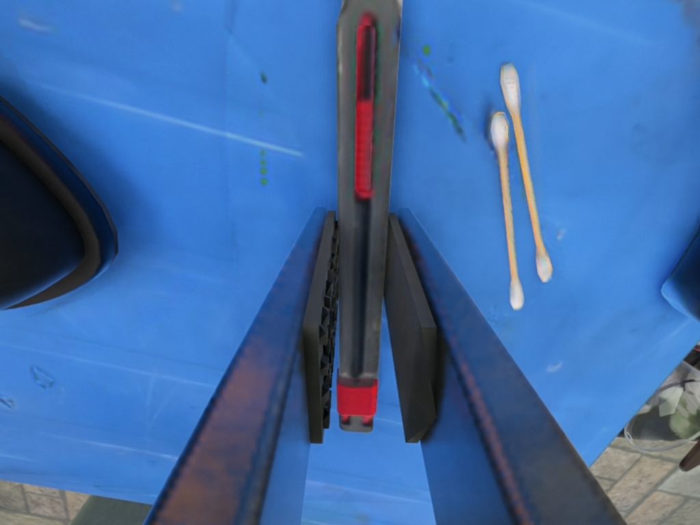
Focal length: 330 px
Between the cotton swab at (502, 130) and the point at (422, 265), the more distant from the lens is the cotton swab at (502, 130).
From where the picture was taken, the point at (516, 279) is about 116 millimeters away.
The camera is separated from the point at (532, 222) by 107 millimeters.
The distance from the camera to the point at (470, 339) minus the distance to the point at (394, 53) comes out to -26 millimeters.
